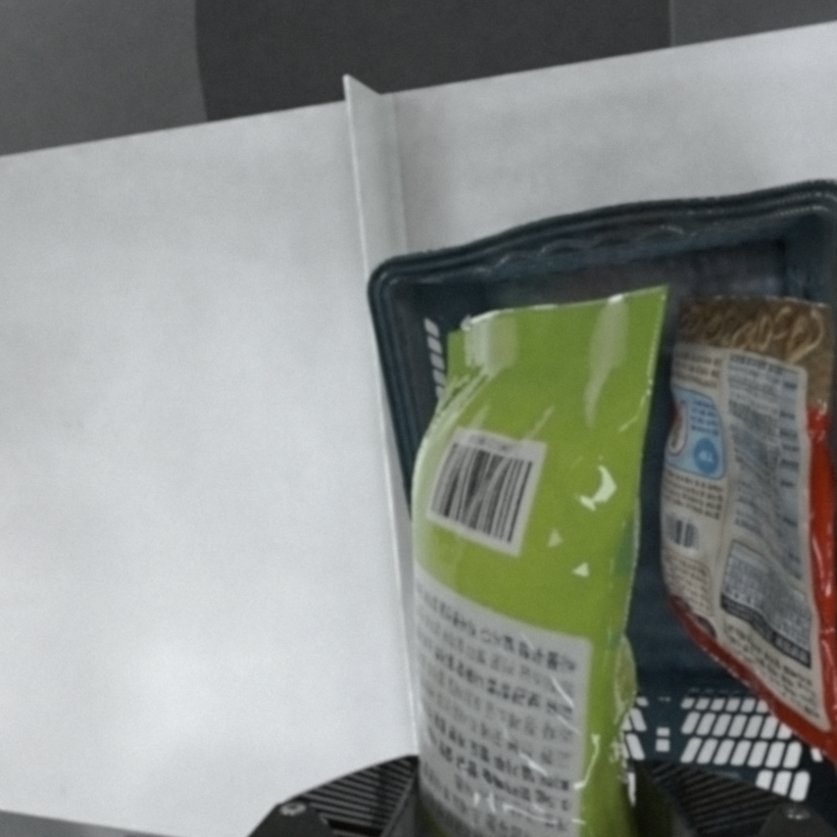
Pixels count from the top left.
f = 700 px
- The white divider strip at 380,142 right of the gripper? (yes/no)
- No
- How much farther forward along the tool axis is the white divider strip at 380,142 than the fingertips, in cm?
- About 22.9 cm
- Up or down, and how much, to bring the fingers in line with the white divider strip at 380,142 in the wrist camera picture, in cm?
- Up by 32.6 cm
